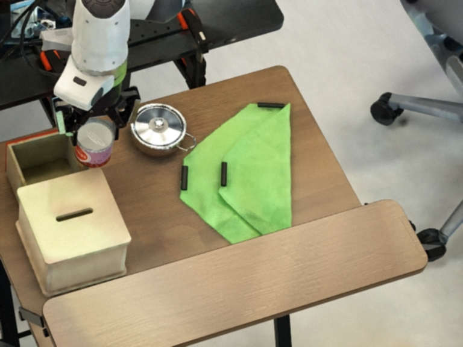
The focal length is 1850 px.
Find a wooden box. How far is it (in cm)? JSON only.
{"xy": [51, 179], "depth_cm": 307.6}
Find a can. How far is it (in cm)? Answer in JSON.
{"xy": [100, 161], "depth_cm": 306.7}
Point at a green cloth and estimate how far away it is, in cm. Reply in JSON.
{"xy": [232, 196], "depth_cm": 321.7}
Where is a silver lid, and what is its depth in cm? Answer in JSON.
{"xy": [167, 130], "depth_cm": 324.9}
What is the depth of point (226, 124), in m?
3.313
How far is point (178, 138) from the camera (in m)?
3.246
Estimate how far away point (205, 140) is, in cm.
328.7
